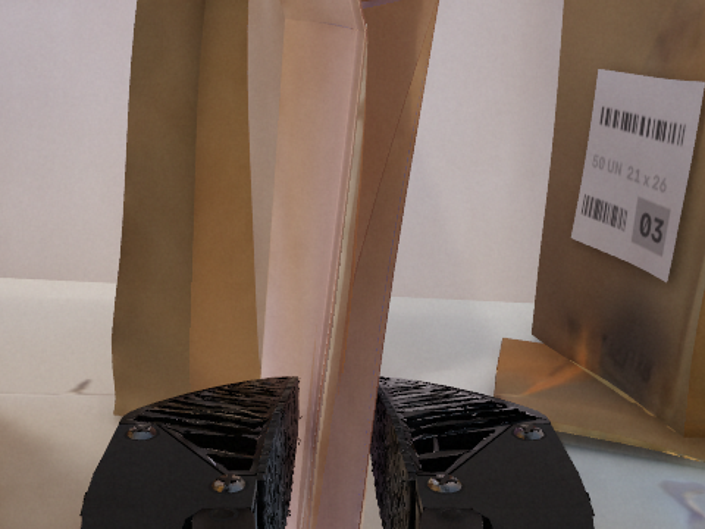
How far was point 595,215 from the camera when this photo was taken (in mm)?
512

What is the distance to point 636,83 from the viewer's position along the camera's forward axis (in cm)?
47.2

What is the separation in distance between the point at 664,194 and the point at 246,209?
21.4cm

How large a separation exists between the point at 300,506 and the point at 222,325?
0.705 feet

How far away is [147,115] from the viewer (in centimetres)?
38.3

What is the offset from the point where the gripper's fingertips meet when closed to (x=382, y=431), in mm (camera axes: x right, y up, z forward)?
(10, -1, -35)

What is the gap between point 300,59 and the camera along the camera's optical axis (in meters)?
0.252

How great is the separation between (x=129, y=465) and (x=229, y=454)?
1.5cm

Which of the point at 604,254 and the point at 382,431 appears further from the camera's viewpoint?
the point at 604,254

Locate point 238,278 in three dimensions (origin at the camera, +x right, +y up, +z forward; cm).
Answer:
(-5.1, -0.6, 39.5)

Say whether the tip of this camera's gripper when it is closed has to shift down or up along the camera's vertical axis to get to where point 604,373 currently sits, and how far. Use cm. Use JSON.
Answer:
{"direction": "down", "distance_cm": 3.2}

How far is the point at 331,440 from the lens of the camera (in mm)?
172

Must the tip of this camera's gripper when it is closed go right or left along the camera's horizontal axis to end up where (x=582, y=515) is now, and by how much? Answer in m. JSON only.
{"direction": "right", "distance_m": 0.035}

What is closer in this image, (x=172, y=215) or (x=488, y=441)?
(x=488, y=441)

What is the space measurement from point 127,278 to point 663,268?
0.866ft

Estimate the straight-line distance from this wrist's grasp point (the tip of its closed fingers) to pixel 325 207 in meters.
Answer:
0.044

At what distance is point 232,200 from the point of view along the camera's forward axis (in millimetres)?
390

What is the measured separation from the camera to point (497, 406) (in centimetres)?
15.9

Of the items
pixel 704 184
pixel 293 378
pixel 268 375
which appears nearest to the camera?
pixel 293 378

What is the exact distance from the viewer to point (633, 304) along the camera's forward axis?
1.583 feet

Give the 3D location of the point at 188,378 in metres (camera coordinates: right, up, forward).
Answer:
(-0.076, -0.053, 0.408)

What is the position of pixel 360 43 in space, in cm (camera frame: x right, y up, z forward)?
(0.1, 3.6, 14.3)

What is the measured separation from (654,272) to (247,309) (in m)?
0.212

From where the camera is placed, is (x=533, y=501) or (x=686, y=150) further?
(x=686, y=150)

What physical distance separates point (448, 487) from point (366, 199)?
57 mm

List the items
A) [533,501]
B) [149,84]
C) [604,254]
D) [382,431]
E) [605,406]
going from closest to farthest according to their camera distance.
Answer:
[533,501] < [382,431] < [149,84] < [605,406] < [604,254]

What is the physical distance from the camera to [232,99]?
1.249 feet
